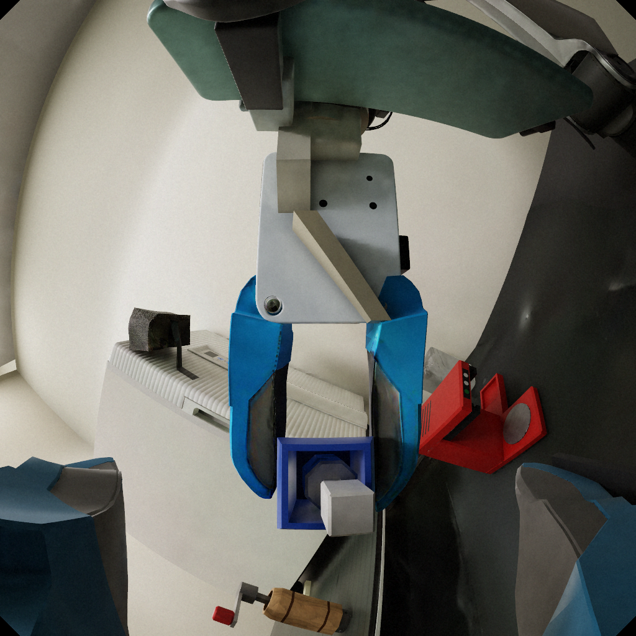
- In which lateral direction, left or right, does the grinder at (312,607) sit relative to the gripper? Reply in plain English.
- To reach the grinder at (312,607), the hand has to go left.
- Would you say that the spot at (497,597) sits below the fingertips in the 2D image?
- Yes.
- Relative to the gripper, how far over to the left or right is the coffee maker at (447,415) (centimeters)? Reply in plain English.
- Centering the tool tip on the coffee maker at (447,415) calls for a sideways translation of 14.9 cm to the right.
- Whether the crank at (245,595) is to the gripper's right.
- no
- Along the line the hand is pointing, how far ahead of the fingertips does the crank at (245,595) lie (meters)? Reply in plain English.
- Looking down the gripper's axis, the fingertips are behind the crank at (245,595) by 0.181 m.
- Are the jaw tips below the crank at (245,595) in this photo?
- No.
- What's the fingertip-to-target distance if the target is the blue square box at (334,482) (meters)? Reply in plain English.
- The Euclidean distance from the gripper fingertips to the blue square box at (334,482) is 0.031 m.
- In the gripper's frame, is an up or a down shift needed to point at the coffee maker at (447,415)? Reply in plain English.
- To aim directly at the coffee maker at (447,415), the end effector must shift, in its own frame, down.
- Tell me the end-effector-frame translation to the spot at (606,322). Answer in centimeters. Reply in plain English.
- Using the gripper's own axes, the move from the fingertips to the spot at (606,322) is 34.3 cm to the right, 7.6 cm up and 16.3 cm forward.
